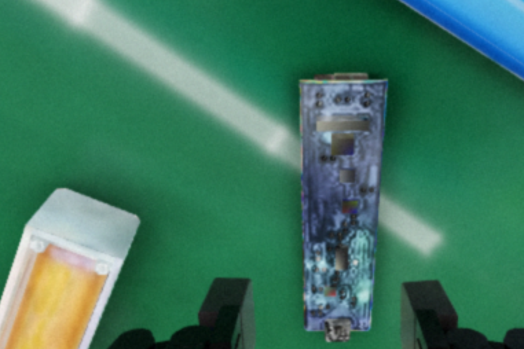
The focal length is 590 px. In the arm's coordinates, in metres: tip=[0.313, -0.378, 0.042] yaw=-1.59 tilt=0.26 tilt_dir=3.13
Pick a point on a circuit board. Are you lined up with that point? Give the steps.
Circuit board: pixel (354, 195)
Spot straight below the gripper: (324, 202)
Offset right in the image ≈ 0.009 m
Offset up in the image ≈ 0.003 m
Image right, in the arm's axes = (cos(yaw), sin(yaw)) = (cos(-1.59), sin(-1.59)) = (-0.019, -1.000)
Image up, in the arm's axes = (-sin(yaw), cos(yaw)) = (1.000, -0.019)
Move = offset right * image right + offset up * image up = 0.009 * (-0.019, -1.000) + 0.003 * (1.000, -0.019) = (0.003, -0.009) m
New position = tip + move = (0.313, -0.378) + (0.003, -0.009) = (0.316, -0.387) m
Length of the move = sqrt(0.003^2 + (-0.009)^2) = 0.009 m
Lined up (within 0.02 m)? 0.009 < 0.02, so yes
